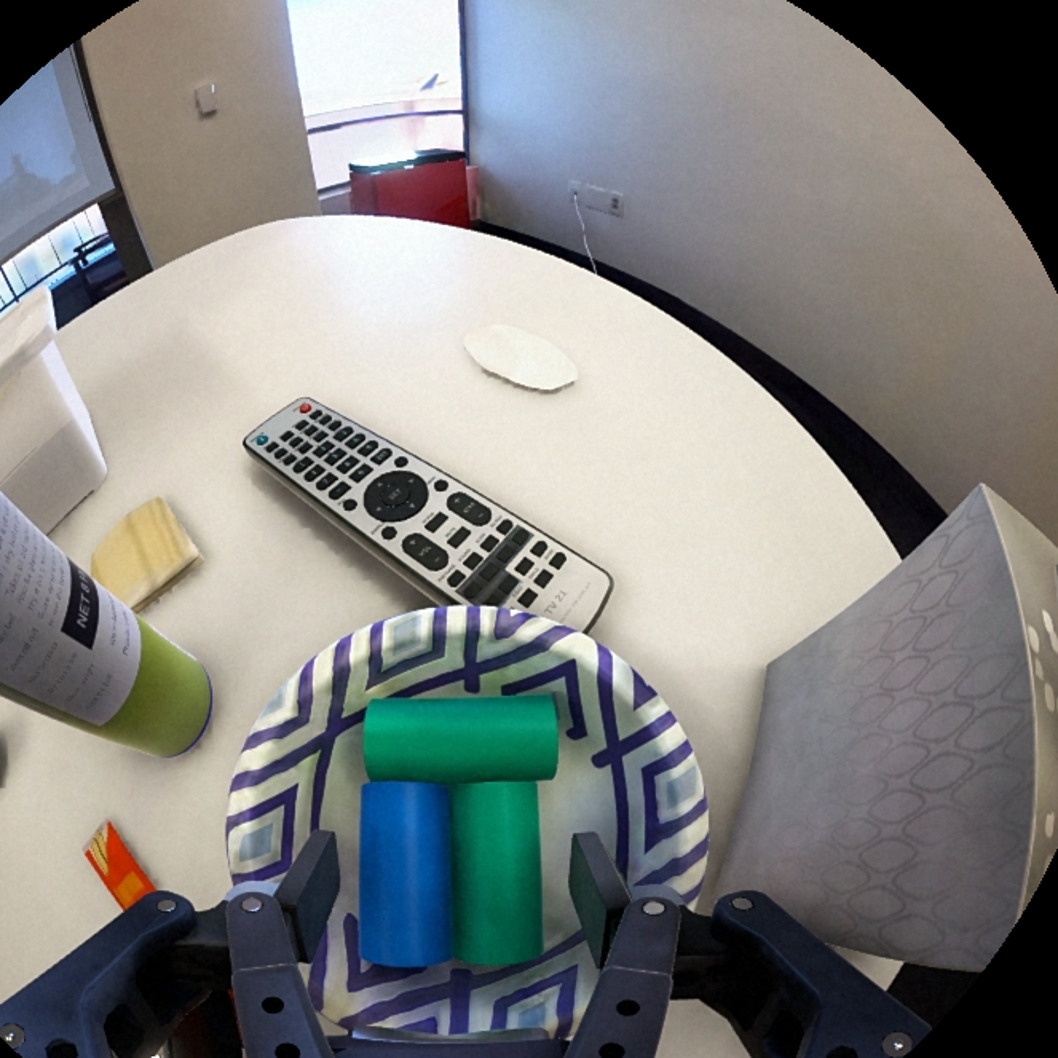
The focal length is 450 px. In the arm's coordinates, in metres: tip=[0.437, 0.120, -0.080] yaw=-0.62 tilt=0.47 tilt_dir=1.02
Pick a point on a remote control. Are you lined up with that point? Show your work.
Remote control: pixel (331, 452)
Where the gripper would land: (456, 854)
Gap right in the image: about -0.064 m
Gap up in the image: about 0.174 m
Image right, in the arm's axes = (cos(yaw), sin(yaw)) = (cos(-0.62), sin(-0.62)) = (0.814, -0.581)
Image up, in the arm's axes = (-sin(yaw), cos(yaw)) = (0.581, 0.814)
Move = gap right * image right + gap up * image up = -0.064 * (0.814, -0.581) + 0.174 * (0.581, 0.814) = (0.049, 0.179) m
Target = tip + move = (0.437, 0.120) + (0.049, 0.179) = (0.486, 0.299) m
Distance to move = sqrt(0.049^2 + 0.179^2) = 0.186 m
Lined up (within 0.02 m)? 0.186 >= 0.02, so no
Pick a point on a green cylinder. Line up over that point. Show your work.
Green cylinder: pixel (414, 746)
Where the gripper would land: (456, 854)
Gap right in the image: about -0.012 m
Gap up in the image: about 0.034 m
Image right, in the arm's axes = (cos(yaw), sin(yaw)) = (cos(-0.62), sin(-0.62)) = (0.814, -0.581)
Image up, in the arm's axes = (-sin(yaw), cos(yaw)) = (0.581, 0.814)
Move = gap right * image right + gap up * image up = -0.012 * (0.814, -0.581) + 0.034 * (0.581, 0.814) = (0.010, 0.035) m
Target = tip + move = (0.437, 0.120) + (0.010, 0.035) = (0.447, 0.155) m
Distance to move = sqrt(0.010^2 + 0.035^2) = 0.036 m
Lined up before moving (within 0.02 m)? 0.036 >= 0.02, so no
